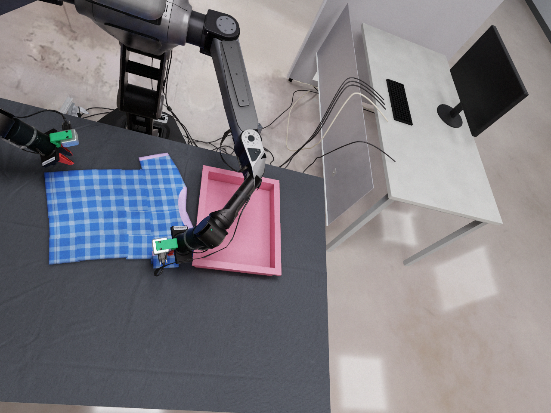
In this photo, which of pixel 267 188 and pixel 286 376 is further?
pixel 267 188

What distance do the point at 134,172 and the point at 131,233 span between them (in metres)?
0.231

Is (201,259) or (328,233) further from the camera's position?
(328,233)

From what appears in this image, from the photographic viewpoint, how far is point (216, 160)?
1.407 meters

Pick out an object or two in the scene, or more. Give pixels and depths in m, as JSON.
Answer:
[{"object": "shirt", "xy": [98, 220], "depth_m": 1.129}, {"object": "keyboard", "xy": [397, 90], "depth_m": 2.312}]

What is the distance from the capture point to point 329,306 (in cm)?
232.4

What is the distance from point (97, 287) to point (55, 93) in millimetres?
1890

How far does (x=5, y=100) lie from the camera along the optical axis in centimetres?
121.9

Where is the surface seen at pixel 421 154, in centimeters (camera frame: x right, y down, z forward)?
(84.6, -30.1, 210.7)

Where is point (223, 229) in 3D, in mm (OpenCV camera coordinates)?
(-135, 59, 946)

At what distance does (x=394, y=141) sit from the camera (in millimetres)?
2077

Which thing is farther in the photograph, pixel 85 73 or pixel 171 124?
pixel 85 73

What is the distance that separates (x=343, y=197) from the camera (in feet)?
6.554

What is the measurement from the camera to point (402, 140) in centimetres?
211.0

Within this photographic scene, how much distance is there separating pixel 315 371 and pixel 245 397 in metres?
0.240

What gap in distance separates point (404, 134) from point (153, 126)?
1464 millimetres

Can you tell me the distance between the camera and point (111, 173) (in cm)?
122.1

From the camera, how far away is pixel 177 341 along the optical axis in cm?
104.5
